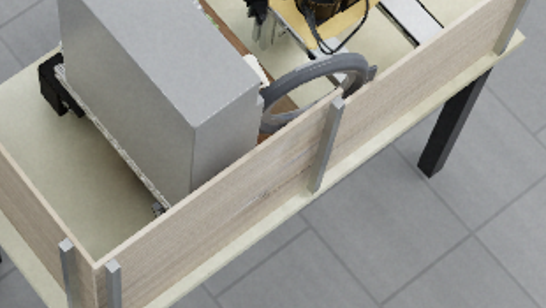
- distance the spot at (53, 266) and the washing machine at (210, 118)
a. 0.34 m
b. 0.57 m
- b
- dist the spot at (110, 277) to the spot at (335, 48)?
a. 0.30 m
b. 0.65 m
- b
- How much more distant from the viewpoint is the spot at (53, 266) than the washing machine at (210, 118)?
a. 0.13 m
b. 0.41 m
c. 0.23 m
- b
